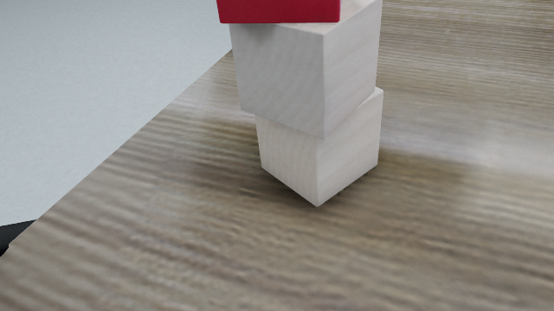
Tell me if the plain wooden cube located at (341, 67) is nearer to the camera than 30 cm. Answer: Yes
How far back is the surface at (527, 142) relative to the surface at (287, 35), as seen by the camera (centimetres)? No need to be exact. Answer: ~5 cm
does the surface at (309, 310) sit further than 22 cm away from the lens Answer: No
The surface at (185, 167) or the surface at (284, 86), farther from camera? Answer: The surface at (185, 167)
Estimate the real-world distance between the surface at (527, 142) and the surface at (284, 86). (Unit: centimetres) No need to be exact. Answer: ~10 cm
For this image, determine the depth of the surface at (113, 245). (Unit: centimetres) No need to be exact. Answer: ~13 cm
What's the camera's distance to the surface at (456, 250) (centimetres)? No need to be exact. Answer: ~12 cm
